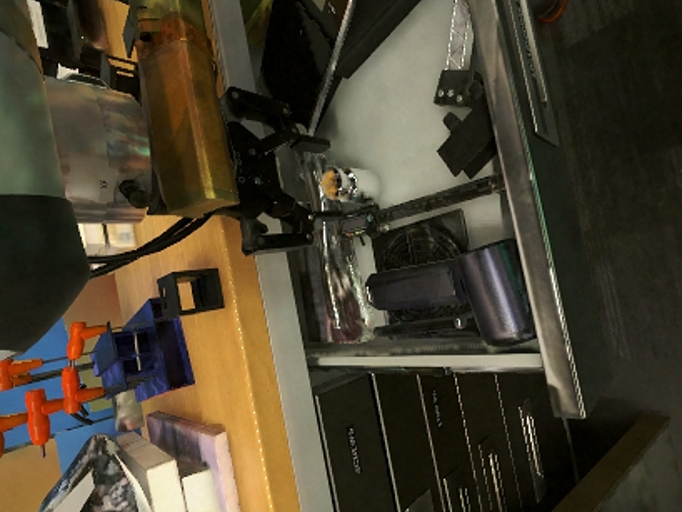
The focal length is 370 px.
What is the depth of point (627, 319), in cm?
95.9
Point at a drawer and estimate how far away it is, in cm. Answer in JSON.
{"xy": [451, 436], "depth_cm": 58.3}
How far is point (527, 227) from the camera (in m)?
0.24
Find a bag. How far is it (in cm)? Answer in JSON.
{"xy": [105, 501], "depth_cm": 45.0}
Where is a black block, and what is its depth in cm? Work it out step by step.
Location: (209, 279)
Edges: (160, 297), (221, 287)
Size in the image = √((221 − 160)² + (297 − 287)²) = 62 px
Physical size ≈ 6.8 cm
Distance from the camera = focal length × physical size ÷ size in the image = 370 × 6.8 ÷ 62 = 40.6 cm
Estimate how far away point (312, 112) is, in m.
0.45
